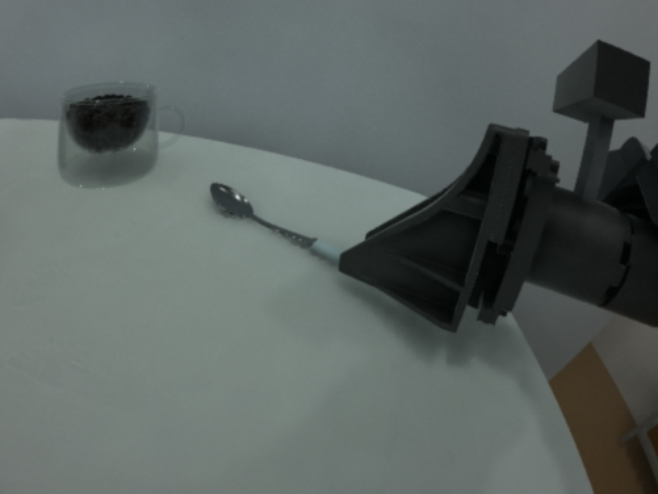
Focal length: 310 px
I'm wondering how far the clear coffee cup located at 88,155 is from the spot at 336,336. My estimate is 222 mm.
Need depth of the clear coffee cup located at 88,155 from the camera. That's 183 mm.
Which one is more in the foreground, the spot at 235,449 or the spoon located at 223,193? The nearer one is the spot at 235,449.
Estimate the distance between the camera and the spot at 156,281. That's 156 mm.
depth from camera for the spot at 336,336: Roughly 164 mm.
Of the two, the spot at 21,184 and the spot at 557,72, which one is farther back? It's the spot at 557,72.
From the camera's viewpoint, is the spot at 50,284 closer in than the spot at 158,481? No
